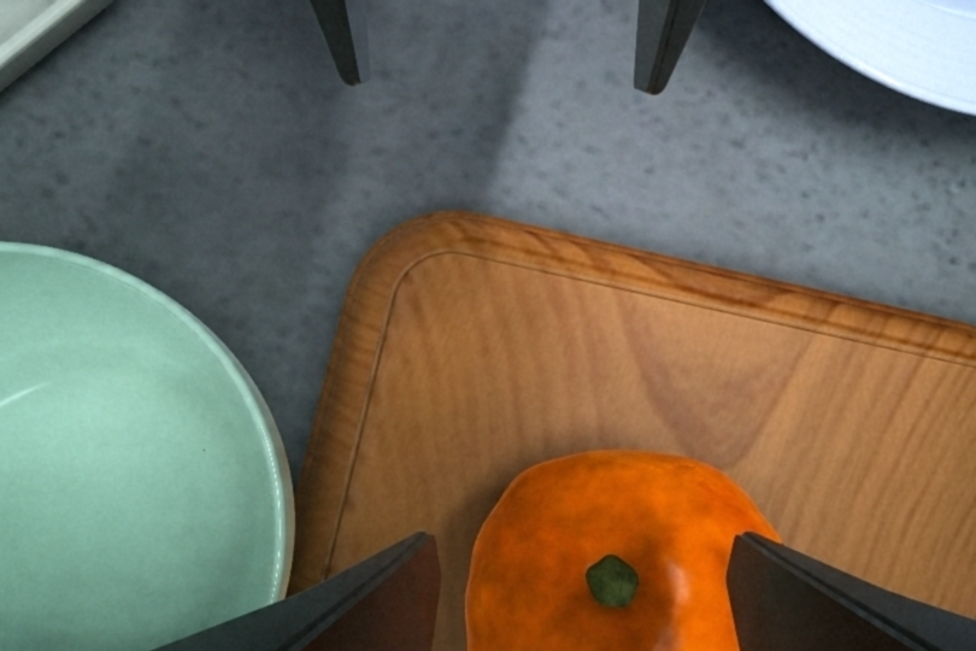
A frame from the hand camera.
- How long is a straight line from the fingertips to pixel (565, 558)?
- Roughly 3.0 cm.
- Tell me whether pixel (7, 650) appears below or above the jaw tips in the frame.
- Below.
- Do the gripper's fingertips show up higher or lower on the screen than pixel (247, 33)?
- Lower.
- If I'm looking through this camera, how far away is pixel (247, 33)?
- Roughly 24.2 cm.
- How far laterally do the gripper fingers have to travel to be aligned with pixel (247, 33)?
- 10.4 cm left.
